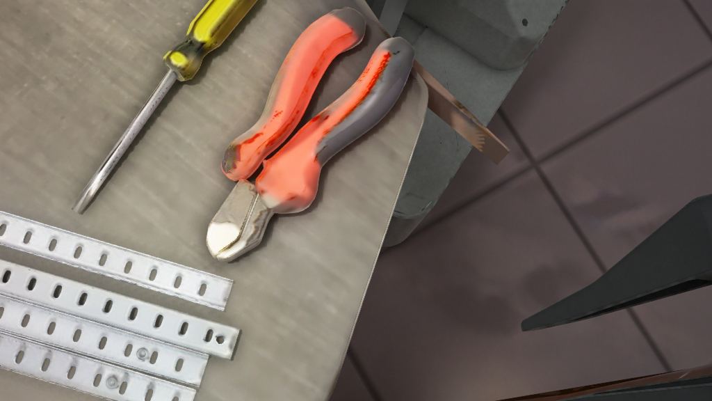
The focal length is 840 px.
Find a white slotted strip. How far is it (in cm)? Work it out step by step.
Pixel: (16, 233)
Endpoints: (107, 276), (117, 245)
Size in the image = √((117 − 107)² + (276 − 245)²) = 33 px
Real size ≈ 1.6 cm
Depth = focal length × real size ÷ size in the image = 840 × 1.6 ÷ 33 = 40.7 cm
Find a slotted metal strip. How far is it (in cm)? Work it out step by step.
Pixel: (44, 317)
Endpoints: (2, 313), (204, 371)
Size in the image = √((204 − 2)² + (371 − 313)²) = 210 px
Real size ≈ 10.2 cm
Depth = focal length × real size ÷ size in the image = 840 × 10.2 ÷ 210 = 40.8 cm
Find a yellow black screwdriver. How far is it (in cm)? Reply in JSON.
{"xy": [213, 20], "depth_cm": 44.8}
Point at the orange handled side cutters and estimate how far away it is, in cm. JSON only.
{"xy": [391, 61], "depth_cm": 45.4}
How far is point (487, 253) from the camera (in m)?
1.441
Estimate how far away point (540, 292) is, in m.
1.435
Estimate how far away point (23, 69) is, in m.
0.447
